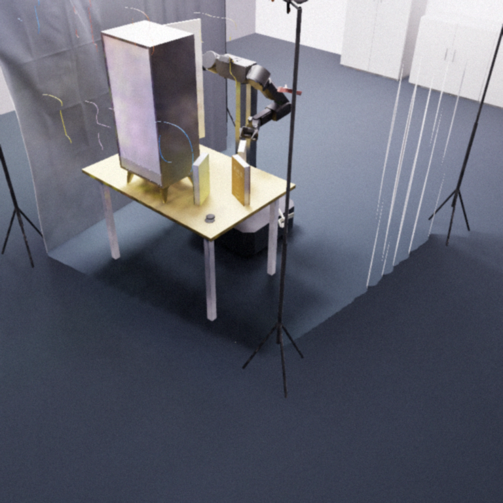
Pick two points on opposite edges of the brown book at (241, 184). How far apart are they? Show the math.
Real span ≈ 28.4 cm
Opposite edges: (241, 158), (241, 204)
Apparent span = 204 - 158 = 46 px
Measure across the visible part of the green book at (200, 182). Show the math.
Real span ≈ 29.3 cm
Opposite edges: (200, 155), (201, 203)
Apparent span = √((201 - 200)² + (203 - 155)²) = 48 px
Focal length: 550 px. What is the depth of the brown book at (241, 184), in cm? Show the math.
Depth = focal length × real span / apparent span = 550 × 28.4 / 46 = 339.6 cm
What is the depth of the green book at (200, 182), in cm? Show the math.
Depth = focal length × real span / apparent span = 550 × 29.3 / 48 = 335.7 cm
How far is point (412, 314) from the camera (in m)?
3.684
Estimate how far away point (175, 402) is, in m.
3.084
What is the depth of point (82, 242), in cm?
427.7
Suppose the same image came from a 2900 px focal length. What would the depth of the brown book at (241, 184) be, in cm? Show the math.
Depth = focal length × real span / apparent span = 2900 × 28.4 / 46 = 1790.4 cm
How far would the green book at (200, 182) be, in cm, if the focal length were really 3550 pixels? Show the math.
Depth = focal length × real span / apparent span = 3550 × 29.3 / 48 = 2167.0 cm
